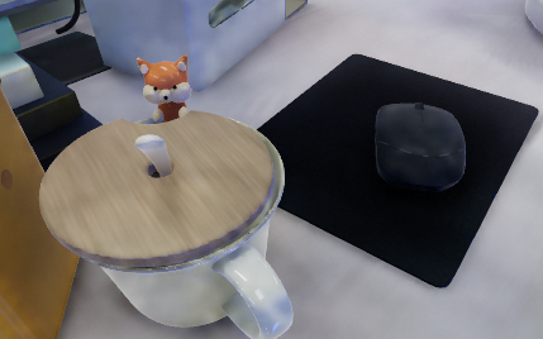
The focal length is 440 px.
Guess how far the wooden mug lid at pixel (176, 211) is from the lens.
About 178 millimetres
Depth of the yellow tin box at pixel (8, 297) from the viewer?
About 186 millimetres
Estimate how far from the lens the white tissue box at pixel (236, 6) is.
About 418 millimetres
Compute the depth of point (346, 278) in camera coordinates.
About 243 millimetres
How much distance lies between the white tissue box at pixel (236, 6) and the yellow tin box at pixel (8, 297), point to point?
About 319 millimetres
distance from camera to point (391, 41)?
About 467 millimetres
